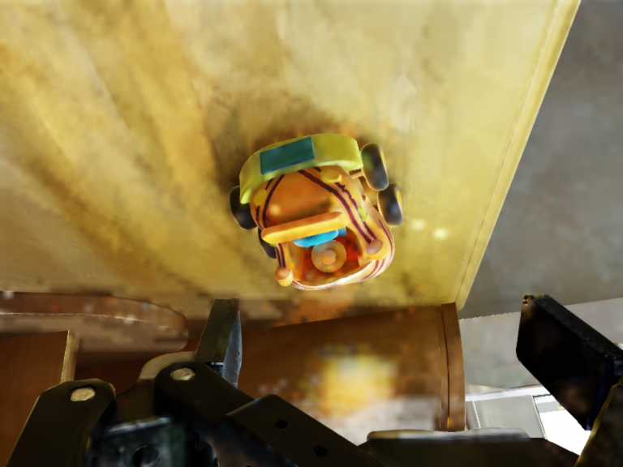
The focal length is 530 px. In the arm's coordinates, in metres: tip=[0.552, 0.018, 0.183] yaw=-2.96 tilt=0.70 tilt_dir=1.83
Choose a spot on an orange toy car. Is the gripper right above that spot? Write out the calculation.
Orange toy car: at (289, 199)
Where the gripper would land: (321, 26)
Gap right in the image ~ -0.018 m
Gap up in the image ~ -0.072 m
Image right, in the arm's axes = (cos(yaw), sin(yaw)) = (cos(-2.96), sin(-2.96)) = (-0.984, -0.181)
Image up, in the arm's axes = (-sin(yaw), cos(yaw)) = (0.181, -0.984)
Move = gap right * image right + gap up * image up = -0.018 * (-0.984, -0.181) + (-0.072) * (0.181, -0.984) = (0.005, 0.074) m
Goal = tip + move = (0.552, 0.018) + (0.005, 0.074) = (0.557, 0.092) m
Length of the move = sqrt(0.005**2 + 0.074**2) = 0.074 m
Lined up (within 0.02 m)? 0.074 >= 0.02, so no
